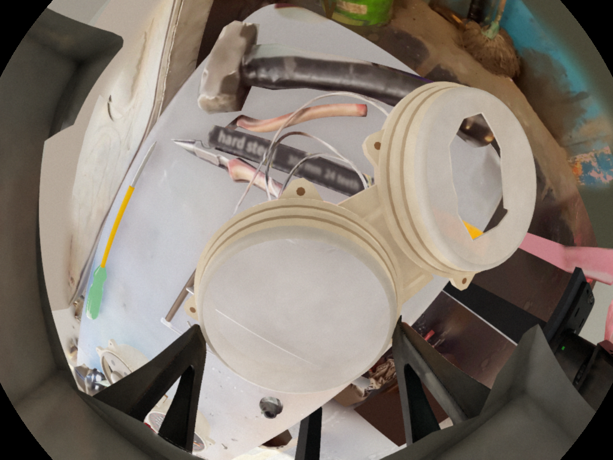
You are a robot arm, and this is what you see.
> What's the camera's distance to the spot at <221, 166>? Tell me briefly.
Roughly 203 mm from the viewpoint.
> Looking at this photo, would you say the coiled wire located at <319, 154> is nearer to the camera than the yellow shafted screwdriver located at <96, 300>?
Yes.
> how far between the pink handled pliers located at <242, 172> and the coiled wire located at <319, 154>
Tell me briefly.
About 69 mm, straight-line.
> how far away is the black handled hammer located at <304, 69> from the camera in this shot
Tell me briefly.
160 mm, roughly.
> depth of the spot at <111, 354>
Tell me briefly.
It's 193 mm away.
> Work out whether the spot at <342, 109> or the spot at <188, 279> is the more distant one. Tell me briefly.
the spot at <188, 279>
